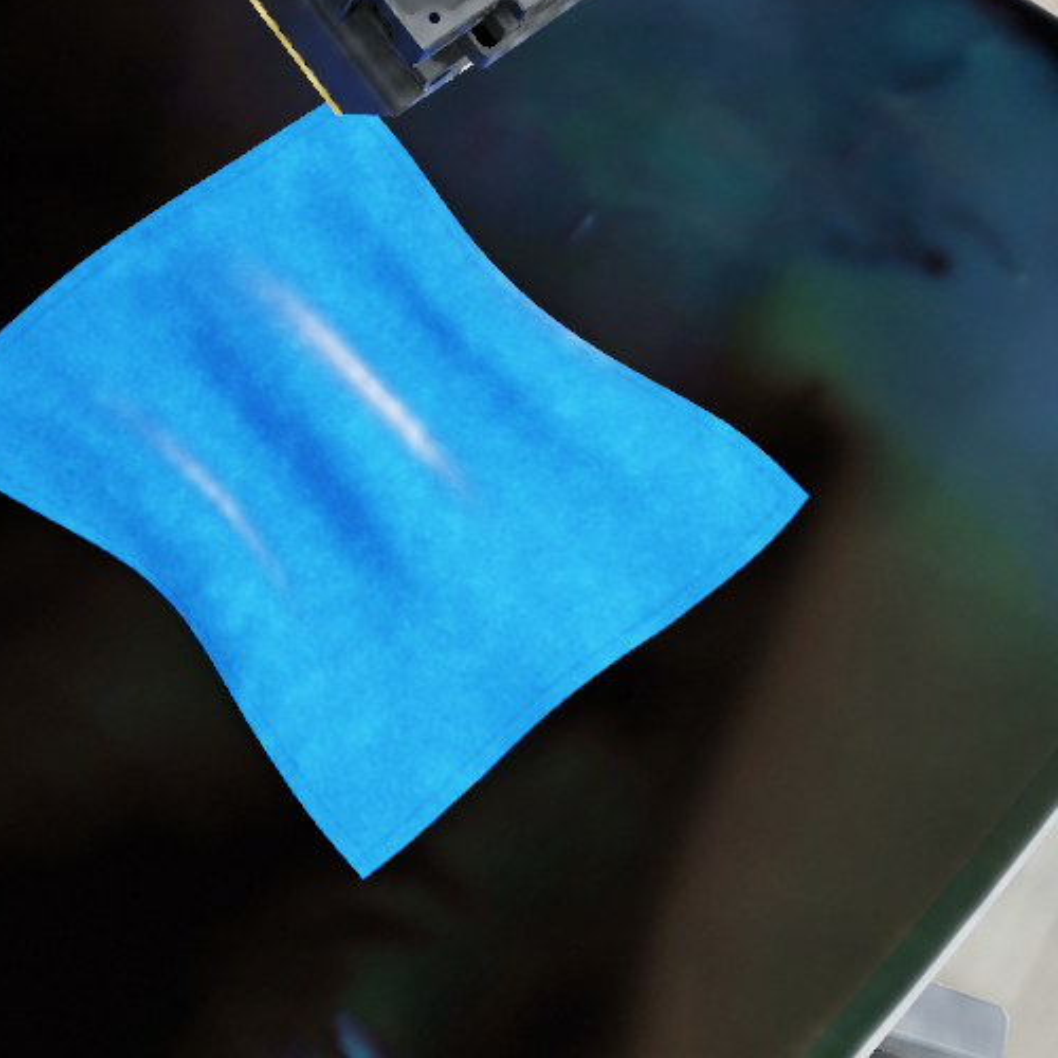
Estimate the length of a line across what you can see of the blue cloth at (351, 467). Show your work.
Physical size ≈ 14.1 cm
Edges: (190, 626), (526, 297)
Apparent size = √((526 - 190)² + (626 - 297)²) = 470 px
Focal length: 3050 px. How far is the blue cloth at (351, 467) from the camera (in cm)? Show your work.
Depth = focal length · physical size / apparent size = 3050 · 14.1 / 470 = 91.5 cm
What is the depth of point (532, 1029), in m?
0.809
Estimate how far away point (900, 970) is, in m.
0.819
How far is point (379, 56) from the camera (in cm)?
65.7
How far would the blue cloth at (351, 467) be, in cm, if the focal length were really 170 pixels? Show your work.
Depth = focal length · physical size / apparent size = 170 · 14.1 / 470 = 5.1 cm
